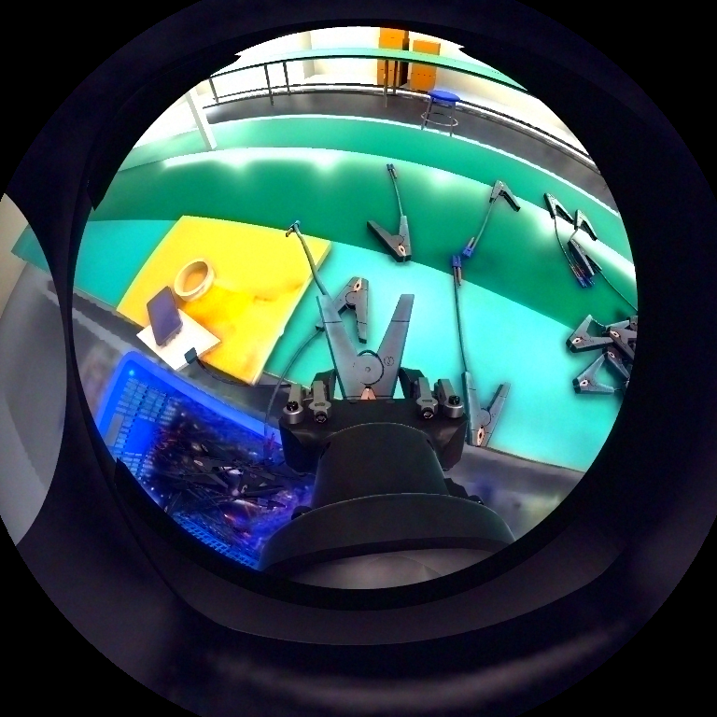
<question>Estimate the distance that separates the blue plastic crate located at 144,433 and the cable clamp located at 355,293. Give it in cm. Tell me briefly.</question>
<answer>They're about 72.3 centimeters apart.</answer>
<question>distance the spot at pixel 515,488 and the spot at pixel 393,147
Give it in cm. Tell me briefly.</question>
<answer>Estimated: 146.0 centimeters.</answer>
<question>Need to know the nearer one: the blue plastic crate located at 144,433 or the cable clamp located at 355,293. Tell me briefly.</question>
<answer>Pretty sure it's the cable clamp.</answer>
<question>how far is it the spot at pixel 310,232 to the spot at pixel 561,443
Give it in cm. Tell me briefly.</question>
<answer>It comes to 66.0 centimeters.</answer>
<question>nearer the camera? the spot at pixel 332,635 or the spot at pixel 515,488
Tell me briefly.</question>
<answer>Closer: the spot at pixel 332,635</answer>
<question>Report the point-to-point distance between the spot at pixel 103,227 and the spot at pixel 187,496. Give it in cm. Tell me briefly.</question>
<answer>Estimated: 106.0 centimeters.</answer>
